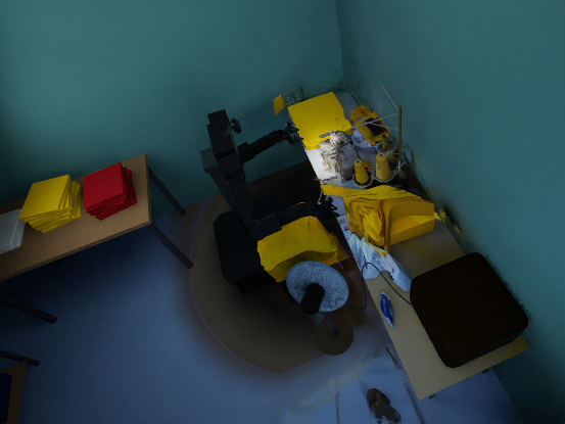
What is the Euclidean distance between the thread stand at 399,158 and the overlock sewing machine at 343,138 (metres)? 0.42 metres
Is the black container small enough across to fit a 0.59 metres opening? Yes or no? yes
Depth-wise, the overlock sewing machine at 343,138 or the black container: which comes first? the black container
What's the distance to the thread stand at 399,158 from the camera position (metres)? 2.07 metres
